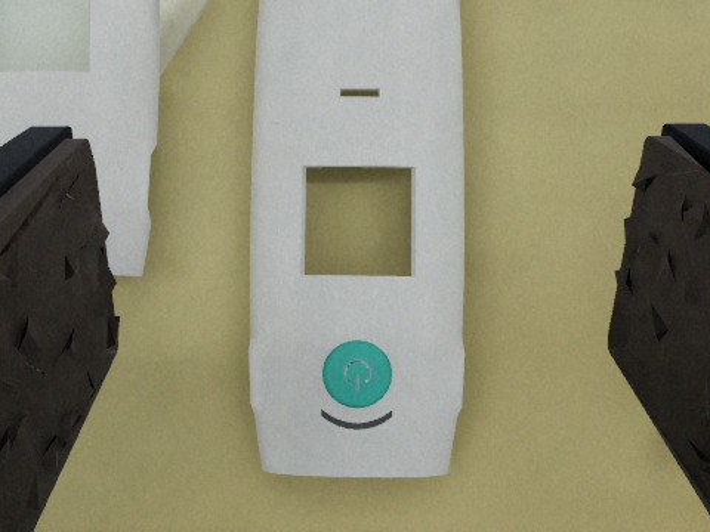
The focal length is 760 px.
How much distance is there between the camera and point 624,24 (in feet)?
0.48

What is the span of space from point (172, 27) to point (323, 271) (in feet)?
0.18

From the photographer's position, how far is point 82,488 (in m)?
0.14

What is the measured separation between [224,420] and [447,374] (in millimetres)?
42

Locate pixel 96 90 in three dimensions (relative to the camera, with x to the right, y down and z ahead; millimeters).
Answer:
(-46, -31, 132)

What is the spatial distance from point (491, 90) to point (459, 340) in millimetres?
48

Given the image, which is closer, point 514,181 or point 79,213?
point 79,213

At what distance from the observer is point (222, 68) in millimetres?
146

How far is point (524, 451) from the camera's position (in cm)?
14.1

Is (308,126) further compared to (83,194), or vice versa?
(308,126)

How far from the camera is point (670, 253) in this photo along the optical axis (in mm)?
69

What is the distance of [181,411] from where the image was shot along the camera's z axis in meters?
0.14

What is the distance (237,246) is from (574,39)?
0.08 metres

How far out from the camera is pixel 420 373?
0.13 m

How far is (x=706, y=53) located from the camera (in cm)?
14.8

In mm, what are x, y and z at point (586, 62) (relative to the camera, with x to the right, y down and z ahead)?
(44, -39, 147)
